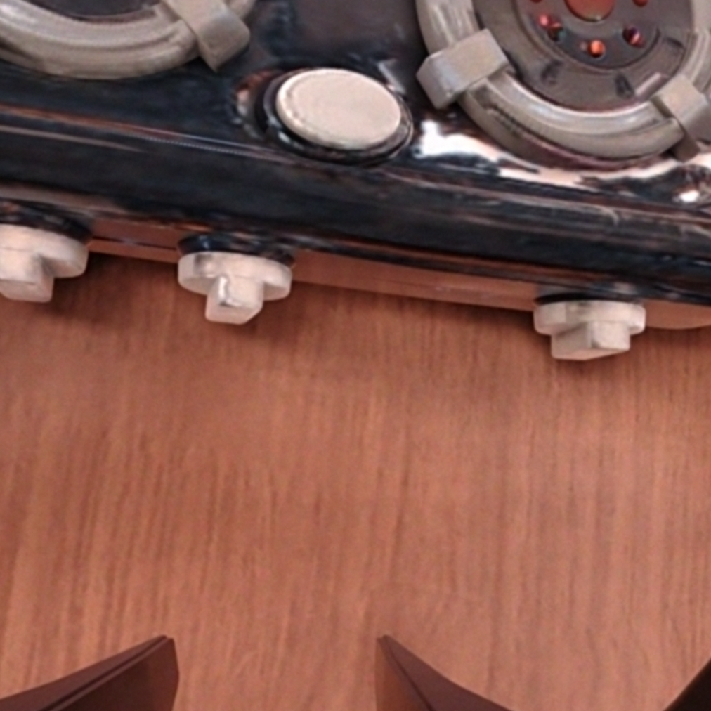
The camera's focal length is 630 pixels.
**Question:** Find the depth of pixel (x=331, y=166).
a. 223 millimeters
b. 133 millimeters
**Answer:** b

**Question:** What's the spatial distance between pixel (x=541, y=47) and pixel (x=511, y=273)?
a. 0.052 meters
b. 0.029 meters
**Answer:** a

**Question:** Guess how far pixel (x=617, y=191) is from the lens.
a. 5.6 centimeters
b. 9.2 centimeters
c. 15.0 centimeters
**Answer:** c

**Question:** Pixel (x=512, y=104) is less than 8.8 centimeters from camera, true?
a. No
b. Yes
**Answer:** a

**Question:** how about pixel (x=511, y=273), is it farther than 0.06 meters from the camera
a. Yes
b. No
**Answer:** a

